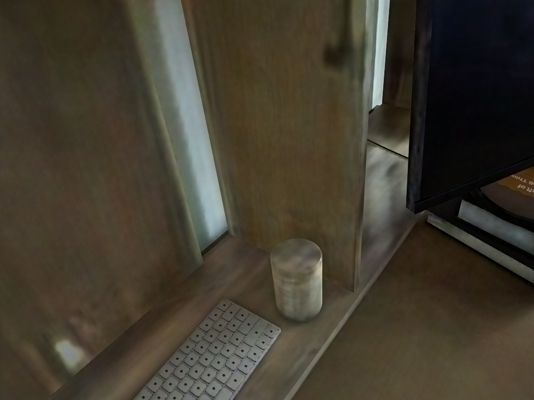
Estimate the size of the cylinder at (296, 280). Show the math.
Physical size ≈ 11.1 cm
Opposite edges: (296, 238), (296, 321)
Size in the image = 321 - 238 = 83 px
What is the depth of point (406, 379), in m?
0.488
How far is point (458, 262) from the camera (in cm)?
62.6
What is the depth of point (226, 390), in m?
0.472
